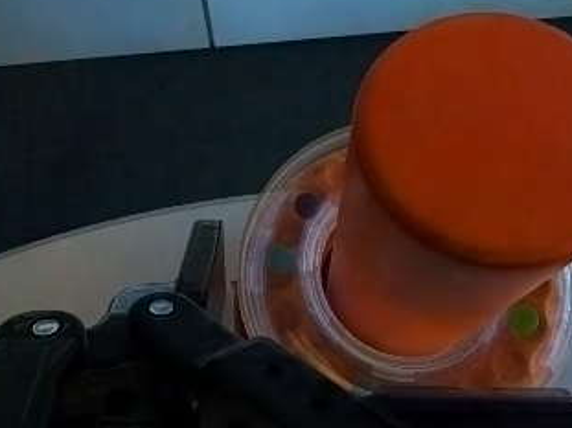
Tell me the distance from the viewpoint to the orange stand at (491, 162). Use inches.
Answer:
~3.5 inches
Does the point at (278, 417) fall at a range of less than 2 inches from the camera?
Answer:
No
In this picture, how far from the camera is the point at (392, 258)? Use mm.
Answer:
~101 millimetres
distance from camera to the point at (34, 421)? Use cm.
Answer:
~8.9 centimetres
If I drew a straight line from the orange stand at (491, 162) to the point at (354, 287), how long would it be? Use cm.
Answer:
~5.1 centimetres
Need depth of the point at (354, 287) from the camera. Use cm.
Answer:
~13.3 centimetres
